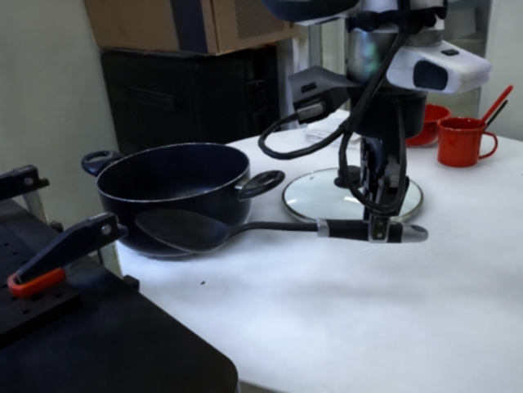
Input: Does a 20 cm opening suffice to grasp the red mug @ <462, 138> across its width?
Output: yes
Input: closer one? the red mug @ <462, 138> / the cooking spoon @ <192, 233>
Output: the cooking spoon
Input: What is the distance between the camera and the red utensil @ <495, 105>? Answer in centimetres. Roughly is fine.
Output: roughly 86 cm
Input: What distance is there between the red mug @ <462, 138> and the cooking spoon @ <192, 233>? Answer in centimetres. Roughly is fine.
Output: roughly 59 cm
